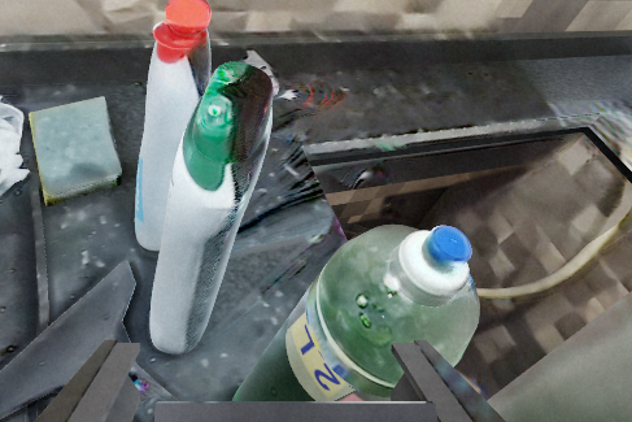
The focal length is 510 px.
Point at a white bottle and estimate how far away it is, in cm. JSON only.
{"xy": [244, 99], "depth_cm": 25.0}
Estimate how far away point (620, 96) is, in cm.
88.6
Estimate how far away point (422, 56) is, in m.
0.800
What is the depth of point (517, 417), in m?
0.296
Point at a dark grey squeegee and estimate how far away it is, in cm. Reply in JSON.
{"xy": [48, 374], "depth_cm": 39.0}
